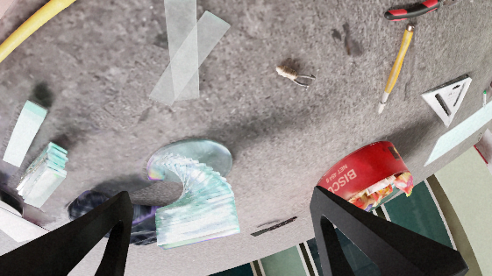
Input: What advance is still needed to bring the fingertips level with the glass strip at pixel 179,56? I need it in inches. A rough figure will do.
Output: 6 inches
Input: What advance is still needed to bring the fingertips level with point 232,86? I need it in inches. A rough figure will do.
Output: 8 inches
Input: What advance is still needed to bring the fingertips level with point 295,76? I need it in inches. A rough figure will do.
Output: 8 inches
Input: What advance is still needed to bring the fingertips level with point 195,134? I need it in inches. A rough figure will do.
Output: 9 inches
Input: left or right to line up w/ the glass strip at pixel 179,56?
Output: left
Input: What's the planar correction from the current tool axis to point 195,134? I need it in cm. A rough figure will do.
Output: left 3 centimeters and down 8 centimeters
